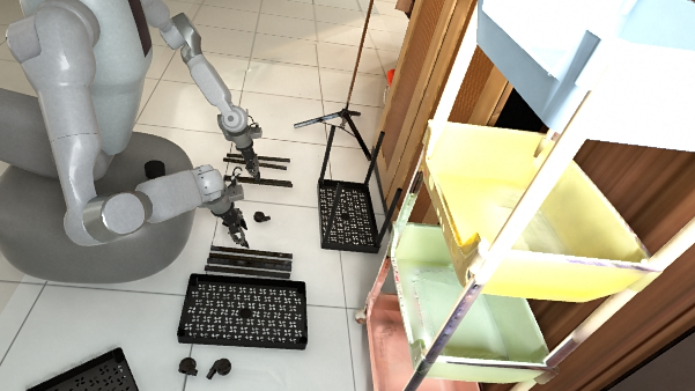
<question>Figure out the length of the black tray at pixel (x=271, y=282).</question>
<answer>about 0.38 m</answer>
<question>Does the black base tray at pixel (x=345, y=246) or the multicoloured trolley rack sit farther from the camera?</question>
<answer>the black base tray</answer>
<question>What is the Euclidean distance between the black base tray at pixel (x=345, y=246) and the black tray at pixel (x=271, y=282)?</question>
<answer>about 0.32 m</answer>
